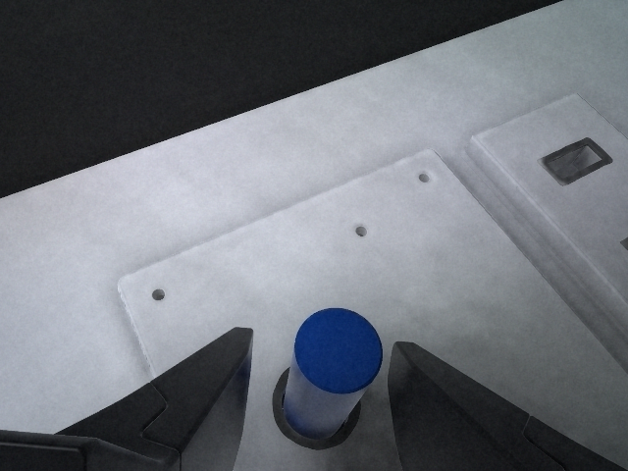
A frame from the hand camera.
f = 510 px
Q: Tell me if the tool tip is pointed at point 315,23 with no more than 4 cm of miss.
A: no
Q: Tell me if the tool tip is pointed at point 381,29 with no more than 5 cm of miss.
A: no
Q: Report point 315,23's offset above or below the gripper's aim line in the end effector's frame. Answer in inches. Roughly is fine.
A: 3 in up
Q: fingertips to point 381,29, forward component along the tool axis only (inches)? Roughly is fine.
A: approx. 6 in
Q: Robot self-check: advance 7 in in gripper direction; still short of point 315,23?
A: no
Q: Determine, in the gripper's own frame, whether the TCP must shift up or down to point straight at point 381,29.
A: up
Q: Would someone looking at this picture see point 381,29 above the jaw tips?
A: yes
